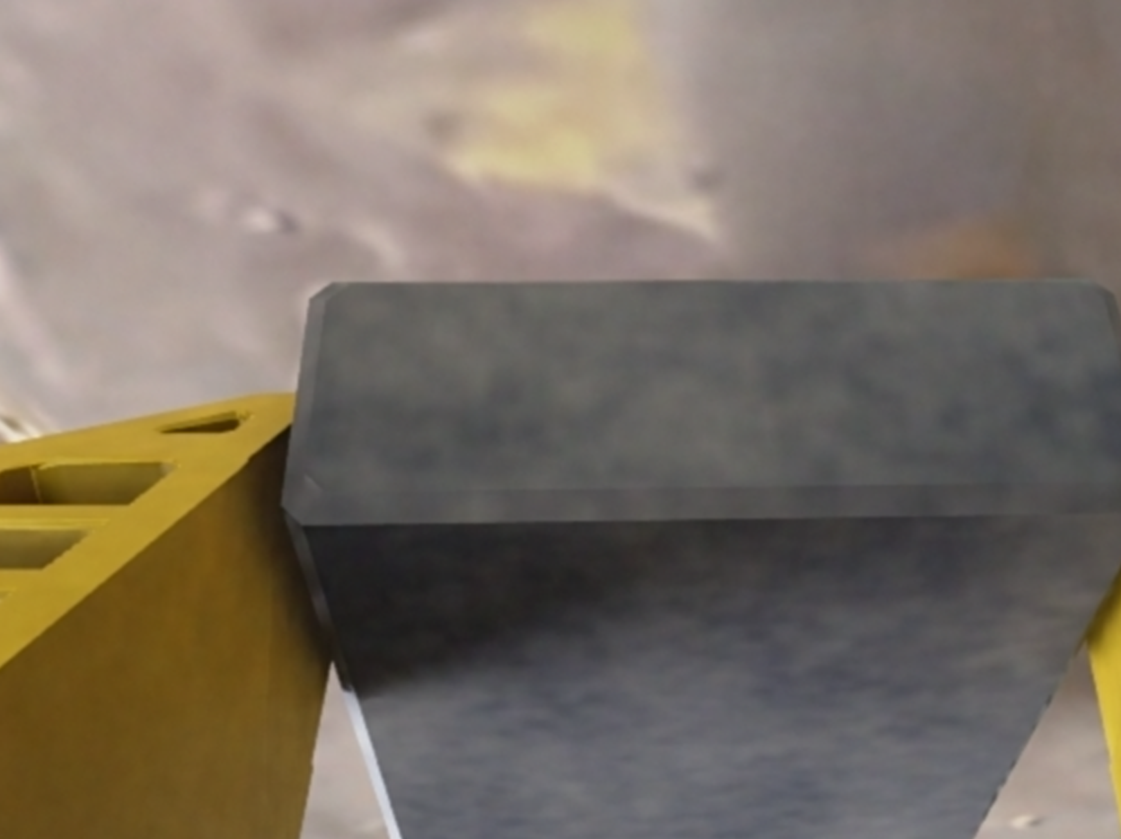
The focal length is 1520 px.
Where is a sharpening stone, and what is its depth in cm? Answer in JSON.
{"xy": [655, 673], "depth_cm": 11.6}
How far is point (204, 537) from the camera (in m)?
0.092
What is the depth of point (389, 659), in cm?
11.2
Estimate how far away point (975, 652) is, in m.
0.116
